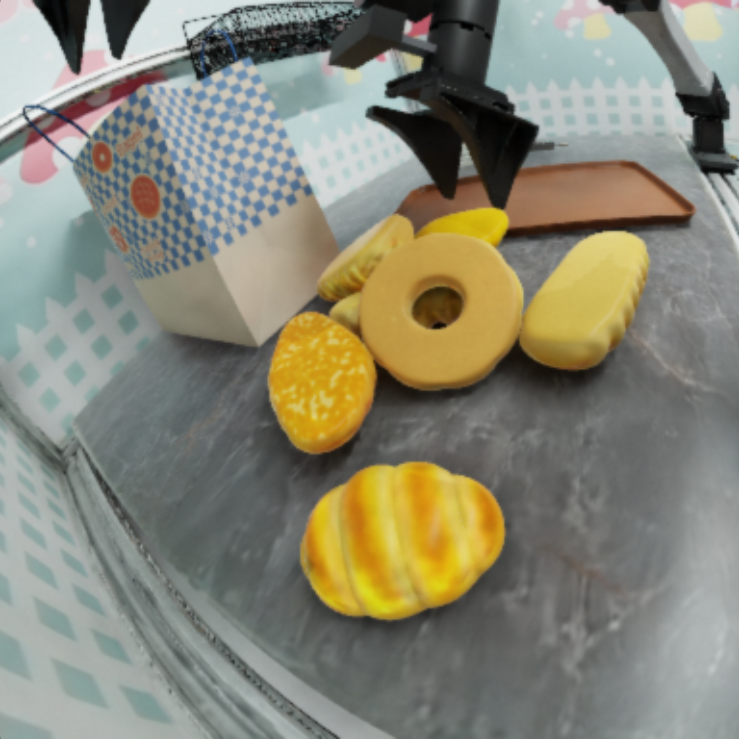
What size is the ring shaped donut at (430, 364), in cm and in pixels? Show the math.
Physical size: about 9.9 cm
Edges: (384, 367), (498, 254)
Size in the image = sqrt((498 - 384)^2 + (367 - 254)^2) = 161 px
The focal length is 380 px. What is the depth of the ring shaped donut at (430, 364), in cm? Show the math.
Distance = focal length * physical size / size in the image = 380 * 9.9 / 161 = 23.4 cm
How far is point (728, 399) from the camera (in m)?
0.165
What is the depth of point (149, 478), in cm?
24.8
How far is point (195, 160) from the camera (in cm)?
26.8
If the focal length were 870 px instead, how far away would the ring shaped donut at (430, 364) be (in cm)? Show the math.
Distance = focal length * physical size / size in the image = 870 * 9.9 / 161 = 53.5 cm
